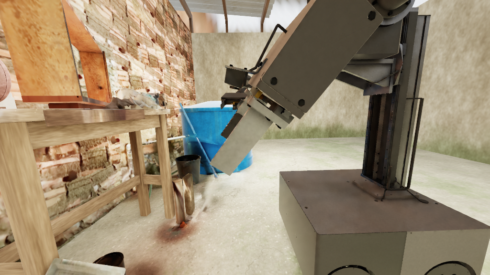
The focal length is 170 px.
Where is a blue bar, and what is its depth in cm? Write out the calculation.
Pixel: (211, 167)
Endpoints: (179, 103), (217, 178)
Span in pixels = √((217 − 179)² + (178 − 103)²) = 84 px
Real span ≈ 89.5 cm
Depth = focal length × real span ÷ span in pixels = 170 × 89.5 ÷ 84 = 181.1 cm
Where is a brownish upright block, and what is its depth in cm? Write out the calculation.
Pixel: (191, 206)
Endpoints: (187, 174), (190, 215)
Span in pixels = √((190 − 187)² + (215 − 174)²) = 41 px
Real span ≈ 28.3 cm
Depth = focal length × real span ÷ span in pixels = 170 × 28.3 ÷ 41 = 117.3 cm
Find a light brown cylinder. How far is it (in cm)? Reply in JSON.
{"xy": [179, 189], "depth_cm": 102.6}
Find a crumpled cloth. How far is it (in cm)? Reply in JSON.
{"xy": [136, 105], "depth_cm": 76.4}
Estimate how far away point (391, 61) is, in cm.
62.0
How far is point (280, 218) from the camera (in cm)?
108.9
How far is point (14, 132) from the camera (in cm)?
40.0
